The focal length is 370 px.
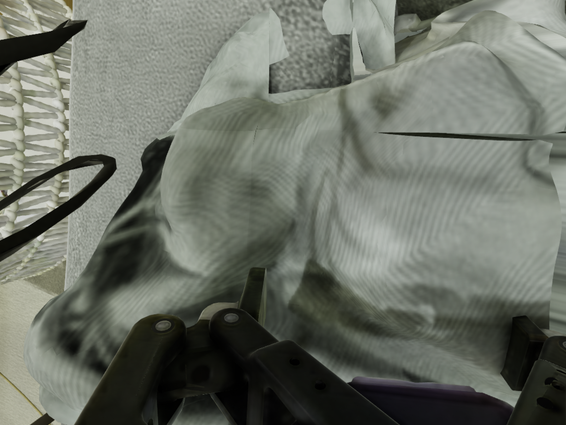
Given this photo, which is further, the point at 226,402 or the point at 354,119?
the point at 354,119

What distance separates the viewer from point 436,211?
0.123 m

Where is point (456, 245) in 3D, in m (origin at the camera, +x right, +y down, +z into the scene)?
(0.059, 0.011, 0.121)

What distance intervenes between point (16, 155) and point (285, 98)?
1.053 feet

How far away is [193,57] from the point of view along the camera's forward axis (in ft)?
0.939

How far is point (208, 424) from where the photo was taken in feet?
0.469

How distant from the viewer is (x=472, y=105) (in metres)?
0.120

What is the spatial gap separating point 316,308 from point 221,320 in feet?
0.220

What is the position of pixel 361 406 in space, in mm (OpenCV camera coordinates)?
(16, 39, 74)

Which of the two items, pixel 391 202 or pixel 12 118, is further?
pixel 12 118

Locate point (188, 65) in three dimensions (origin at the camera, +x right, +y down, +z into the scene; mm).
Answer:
(-75, -116, 289)

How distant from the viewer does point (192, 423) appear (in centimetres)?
14.3

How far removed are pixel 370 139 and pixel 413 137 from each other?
0.064ft

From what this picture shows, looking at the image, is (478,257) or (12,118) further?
(12,118)

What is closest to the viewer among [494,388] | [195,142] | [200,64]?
[494,388]

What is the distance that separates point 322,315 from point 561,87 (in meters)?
0.128

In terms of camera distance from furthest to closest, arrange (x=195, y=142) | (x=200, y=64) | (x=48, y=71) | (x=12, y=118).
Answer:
(x=48, y=71), (x=12, y=118), (x=200, y=64), (x=195, y=142)

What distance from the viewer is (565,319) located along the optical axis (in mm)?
205

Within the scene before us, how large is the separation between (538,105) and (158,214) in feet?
0.619

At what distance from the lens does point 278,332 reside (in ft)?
0.522

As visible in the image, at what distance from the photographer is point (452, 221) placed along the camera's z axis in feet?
0.401

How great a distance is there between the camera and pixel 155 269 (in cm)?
18.0

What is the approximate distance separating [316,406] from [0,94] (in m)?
0.457
